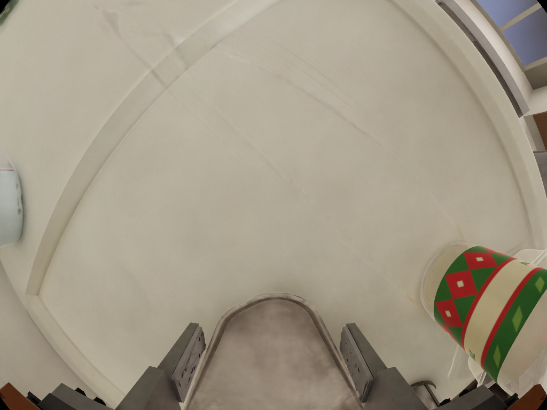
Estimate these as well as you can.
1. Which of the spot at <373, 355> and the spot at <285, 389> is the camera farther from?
The spot at <285, 389>.
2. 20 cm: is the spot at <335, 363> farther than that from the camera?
No.
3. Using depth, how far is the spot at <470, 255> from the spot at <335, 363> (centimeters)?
12.6 cm.
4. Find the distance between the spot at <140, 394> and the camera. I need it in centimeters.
4.5 cm.
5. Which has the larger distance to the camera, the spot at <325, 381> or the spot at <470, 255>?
The spot at <470, 255>.
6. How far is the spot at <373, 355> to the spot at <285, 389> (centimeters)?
5.7 cm.
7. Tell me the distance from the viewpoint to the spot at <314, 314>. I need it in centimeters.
9.5 cm.
